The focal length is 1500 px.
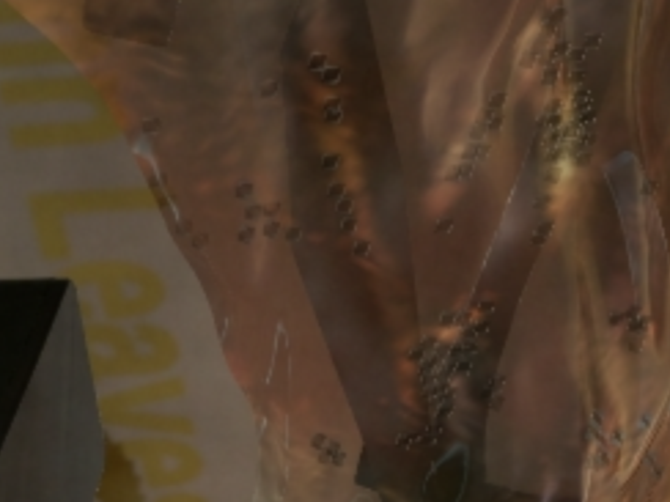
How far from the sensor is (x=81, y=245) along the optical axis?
0.193 m

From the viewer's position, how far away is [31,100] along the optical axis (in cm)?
18.2

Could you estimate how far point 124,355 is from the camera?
0.203 m

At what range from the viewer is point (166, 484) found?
0.706 feet

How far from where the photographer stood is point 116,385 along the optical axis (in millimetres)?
206

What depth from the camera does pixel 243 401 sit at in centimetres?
20.6

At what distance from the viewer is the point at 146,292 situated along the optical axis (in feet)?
0.645

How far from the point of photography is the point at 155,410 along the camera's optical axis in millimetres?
208

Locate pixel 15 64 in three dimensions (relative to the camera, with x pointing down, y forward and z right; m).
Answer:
(-0.022, 0.179, -0.037)

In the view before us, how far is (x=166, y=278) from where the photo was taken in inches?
7.69
